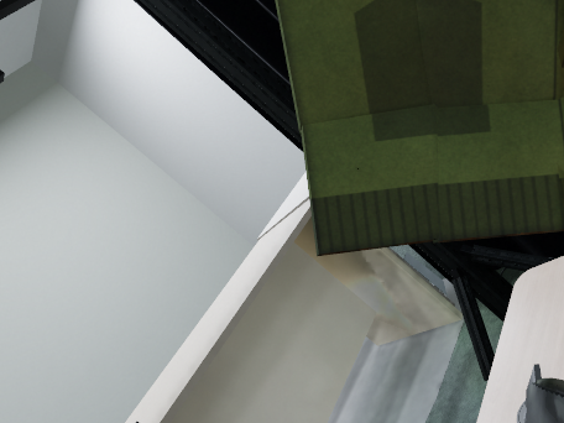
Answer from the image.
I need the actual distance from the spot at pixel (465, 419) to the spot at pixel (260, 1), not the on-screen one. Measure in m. Best guess: 1.51 m.
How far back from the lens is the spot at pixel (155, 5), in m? 1.64 m, roughly.
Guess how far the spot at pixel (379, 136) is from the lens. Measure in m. It's roughly 0.31 m from the lens.
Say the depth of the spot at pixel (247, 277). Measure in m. I'd say 2.05 m.
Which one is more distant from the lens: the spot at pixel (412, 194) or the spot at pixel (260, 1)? It would be the spot at pixel (260, 1).
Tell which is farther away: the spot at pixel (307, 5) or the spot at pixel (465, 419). The farther one is the spot at pixel (465, 419).
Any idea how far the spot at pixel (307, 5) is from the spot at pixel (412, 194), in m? 0.12 m
